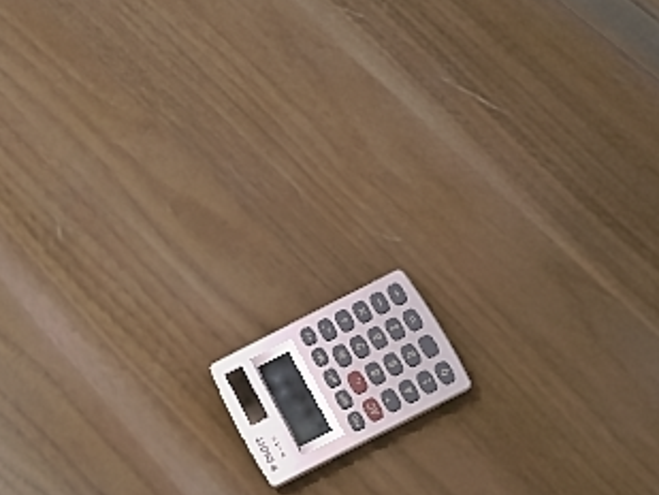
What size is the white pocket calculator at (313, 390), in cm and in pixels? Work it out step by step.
True size ≈ 8.6 cm
Opposite edges: (239, 428), (439, 326)
Size in the image = √((439 - 239)² + (428 - 326)²) = 225 px
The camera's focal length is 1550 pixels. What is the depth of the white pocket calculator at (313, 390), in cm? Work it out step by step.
Distance from the camera = focal length · true size / size in the image = 1550 · 8.6 / 225 = 59.2 cm
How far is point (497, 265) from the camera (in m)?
0.608
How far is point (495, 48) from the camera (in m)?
0.647
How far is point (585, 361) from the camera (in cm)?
58.6
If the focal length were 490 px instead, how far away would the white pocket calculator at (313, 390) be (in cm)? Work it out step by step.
Distance from the camera = focal length · true size / size in the image = 490 · 8.6 / 225 = 18.7 cm
